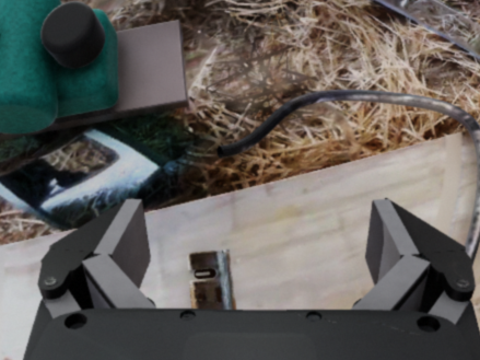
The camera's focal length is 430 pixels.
Operator: my fingertips and the green electric planer seen at <79, 66>: how far apart? Round it.
Robot: approximately 8 in
Operator: Is the dark slotted plate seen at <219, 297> to your left, gripper-wise? Yes or no?
Robot: yes
Operator: Relative to the hand, does the surface at <136, 67> fall on the left or right?
Robot: left
Operator: Give the distance from the end effector fingertips to the black cord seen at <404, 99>. Round it.
Robot: approximately 7 in
Operator: How should the TCP move, along its own three axes, to reach the surface at <14, 120>? Round it.
Robot: left: 7 in, then up: 0 in, then forward: 5 in
Operator: What's the distance from my viewpoint to the dark slotted plate? Round it.
Robot: approximately 10 in
Operator: Along the approach direction, how far is the surface at <136, 67> past the fingertips? Round it.
Robot: approximately 8 in
